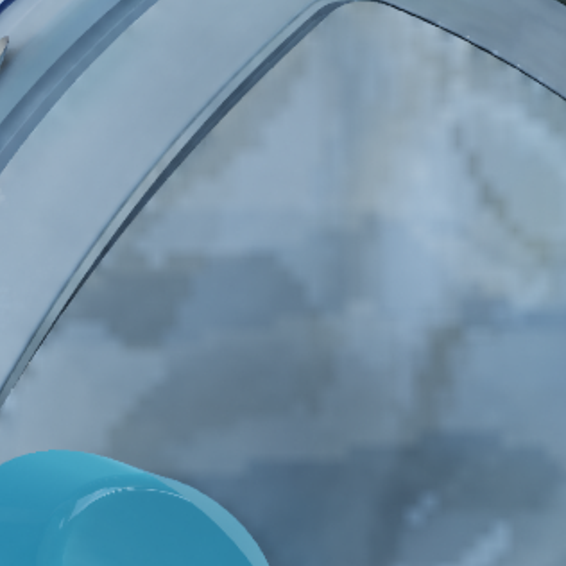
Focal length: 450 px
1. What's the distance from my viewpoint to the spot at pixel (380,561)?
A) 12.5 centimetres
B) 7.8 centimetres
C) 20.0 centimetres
A
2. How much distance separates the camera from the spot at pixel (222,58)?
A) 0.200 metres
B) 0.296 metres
A
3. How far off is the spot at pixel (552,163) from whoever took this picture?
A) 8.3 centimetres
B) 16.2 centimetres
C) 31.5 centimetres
B
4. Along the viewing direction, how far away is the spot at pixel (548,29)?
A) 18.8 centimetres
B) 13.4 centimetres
A
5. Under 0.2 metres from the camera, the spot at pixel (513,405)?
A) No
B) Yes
B
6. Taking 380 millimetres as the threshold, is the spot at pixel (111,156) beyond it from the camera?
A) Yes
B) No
B
